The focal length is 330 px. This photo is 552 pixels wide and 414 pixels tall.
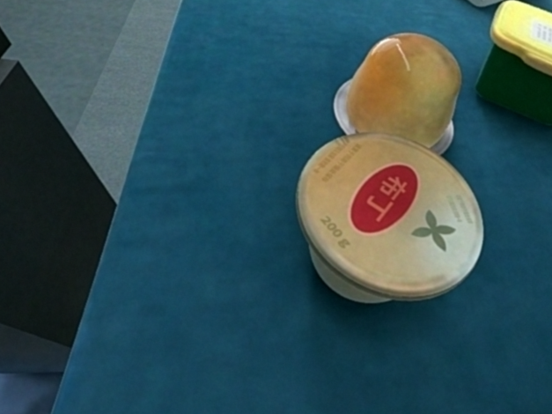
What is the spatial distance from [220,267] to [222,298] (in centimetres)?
1.5

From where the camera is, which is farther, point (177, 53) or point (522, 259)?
point (177, 53)

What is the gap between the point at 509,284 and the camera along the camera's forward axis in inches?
6.34

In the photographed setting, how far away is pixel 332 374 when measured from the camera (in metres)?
0.140

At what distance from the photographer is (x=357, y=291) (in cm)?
13.3

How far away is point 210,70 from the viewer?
0.239 meters

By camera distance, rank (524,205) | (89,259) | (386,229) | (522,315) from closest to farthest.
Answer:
(386,229), (522,315), (524,205), (89,259)

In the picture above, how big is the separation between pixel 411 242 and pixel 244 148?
12.0 cm

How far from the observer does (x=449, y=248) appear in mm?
116

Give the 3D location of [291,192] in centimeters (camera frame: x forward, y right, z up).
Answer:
(18.8, 1.1, 0.9)

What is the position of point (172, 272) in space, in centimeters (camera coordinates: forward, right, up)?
(16.3, -4.5, -3.0)

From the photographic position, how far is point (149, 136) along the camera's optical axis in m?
0.205

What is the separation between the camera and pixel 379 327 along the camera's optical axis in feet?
0.492

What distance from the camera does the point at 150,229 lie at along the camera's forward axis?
0.174 m

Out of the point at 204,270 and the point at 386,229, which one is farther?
the point at 204,270

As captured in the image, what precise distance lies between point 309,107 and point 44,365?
398 millimetres

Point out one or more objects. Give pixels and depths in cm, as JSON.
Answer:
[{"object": "beige round lidded cup", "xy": [432, 238], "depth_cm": 11.8}]

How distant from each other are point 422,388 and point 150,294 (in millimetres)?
126
